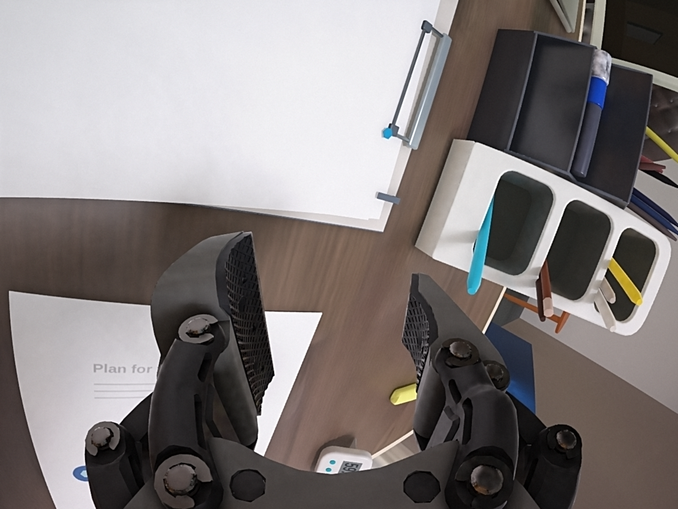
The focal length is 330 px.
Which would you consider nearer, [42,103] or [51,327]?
[42,103]

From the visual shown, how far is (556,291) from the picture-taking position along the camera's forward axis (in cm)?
26.8

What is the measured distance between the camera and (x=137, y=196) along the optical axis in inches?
5.30

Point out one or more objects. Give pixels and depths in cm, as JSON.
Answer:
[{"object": "light blue pencil", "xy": [475, 266], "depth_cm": 21.8}, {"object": "white pen", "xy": [609, 319], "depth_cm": 19.8}, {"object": "clipboard folder", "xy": [435, 54], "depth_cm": 20.8}, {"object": "yellow highlighter", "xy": [410, 392], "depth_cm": 40.8}, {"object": "yellow pen", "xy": [633, 297], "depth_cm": 17.4}]

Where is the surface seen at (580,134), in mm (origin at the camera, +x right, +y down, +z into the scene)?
(201, -100, 214)

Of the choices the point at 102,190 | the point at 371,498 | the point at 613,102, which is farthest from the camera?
the point at 613,102

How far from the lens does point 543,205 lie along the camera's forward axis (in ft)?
0.875

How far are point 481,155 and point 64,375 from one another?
0.330 metres

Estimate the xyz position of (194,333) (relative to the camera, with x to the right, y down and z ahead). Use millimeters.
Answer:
(-29, 16, 61)

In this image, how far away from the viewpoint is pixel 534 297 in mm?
250

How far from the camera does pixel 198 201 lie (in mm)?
156

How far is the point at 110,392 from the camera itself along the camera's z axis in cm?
16.1

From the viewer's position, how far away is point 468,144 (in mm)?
252

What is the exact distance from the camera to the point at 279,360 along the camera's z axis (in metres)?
0.244

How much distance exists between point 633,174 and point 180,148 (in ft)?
1.067

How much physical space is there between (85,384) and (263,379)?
0.135 m

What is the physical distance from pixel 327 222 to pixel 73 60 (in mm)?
174

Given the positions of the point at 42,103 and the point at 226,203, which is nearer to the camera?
the point at 42,103
